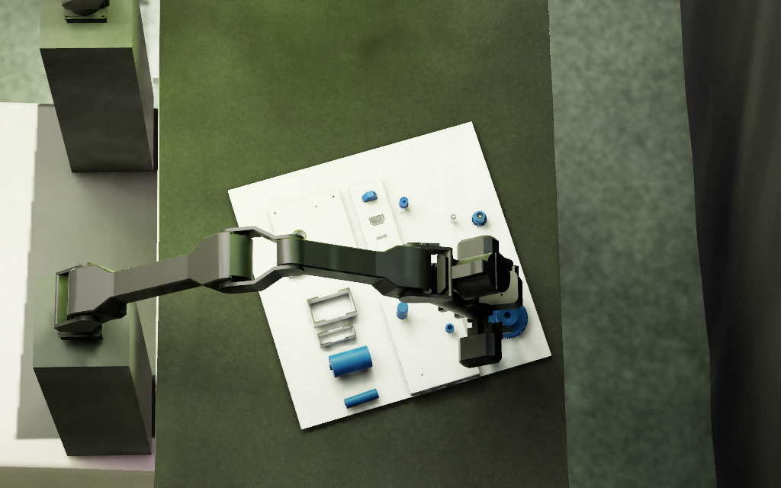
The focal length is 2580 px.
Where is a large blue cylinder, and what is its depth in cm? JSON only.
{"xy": [339, 368], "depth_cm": 372.5}
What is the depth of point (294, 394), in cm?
374.2
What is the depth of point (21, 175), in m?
4.44
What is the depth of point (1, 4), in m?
4.85
